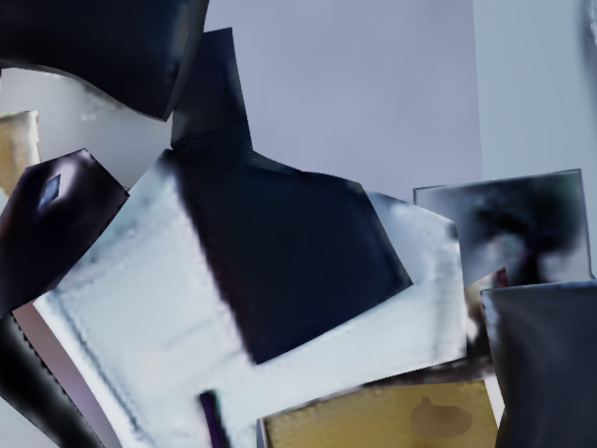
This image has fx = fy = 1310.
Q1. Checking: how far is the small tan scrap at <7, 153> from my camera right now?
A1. The picture puts the small tan scrap at <7, 153> at a depth of 66.3 cm.

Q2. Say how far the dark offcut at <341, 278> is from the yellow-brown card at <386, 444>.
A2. The 3D distance between the dark offcut at <341, 278> and the yellow-brown card at <386, 444> comes to 9.0 cm.

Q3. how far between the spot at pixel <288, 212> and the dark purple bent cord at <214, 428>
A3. The direct distance between the spot at pixel <288, 212> and the dark purple bent cord at <214, 428> works out to 11.7 cm.

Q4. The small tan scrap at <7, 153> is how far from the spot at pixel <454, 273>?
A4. The segment joining the spot at pixel <454, 273> and the small tan scrap at <7, 153> has a length of 23.5 cm.

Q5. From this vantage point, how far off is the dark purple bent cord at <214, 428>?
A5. Along the camera's viewing axis, the dark purple bent cord at <214, 428> is 66.6 cm out.

